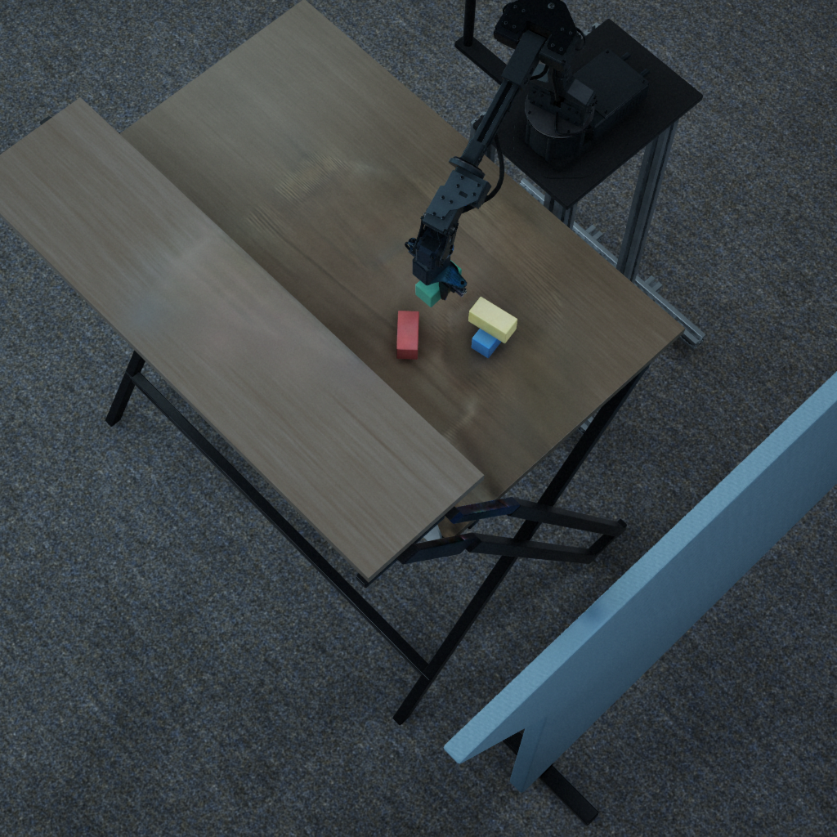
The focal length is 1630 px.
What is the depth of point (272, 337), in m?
2.14
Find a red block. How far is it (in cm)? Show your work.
Location: (409, 348)
Edge pixels: (406, 358), (408, 311)
Size in the image = √((408 − 406)² + (358 − 311)²) = 47 px
True size ≈ 6.6 cm
Distance = focal length × true size / size in the image = 1630 × 6.6 / 47 = 228.9 cm
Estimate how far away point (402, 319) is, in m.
2.27
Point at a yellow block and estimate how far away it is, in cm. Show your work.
Location: (493, 320)
Edge pixels: (472, 307), (513, 332)
Size in the image = √((513 − 472)² + (332 − 307)²) = 48 px
True size ≈ 6.6 cm
Distance = focal length × true size / size in the image = 1630 × 6.6 / 48 = 224.1 cm
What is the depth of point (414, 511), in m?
2.04
